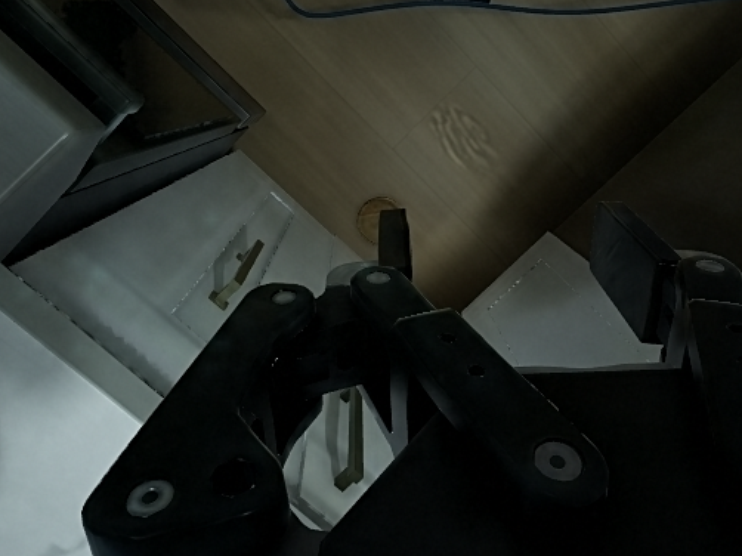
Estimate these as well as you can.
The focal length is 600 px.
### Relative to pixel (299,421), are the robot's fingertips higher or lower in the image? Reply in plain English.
The robot's fingertips are higher in the image.

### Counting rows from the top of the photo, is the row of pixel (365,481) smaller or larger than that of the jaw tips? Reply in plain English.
The row number is larger for pixel (365,481).

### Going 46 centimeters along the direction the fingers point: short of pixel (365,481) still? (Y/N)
N

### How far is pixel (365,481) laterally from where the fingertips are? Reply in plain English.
The lateral offset of pixel (365,481) from the gripper fingertips is 4.2 centimeters left.

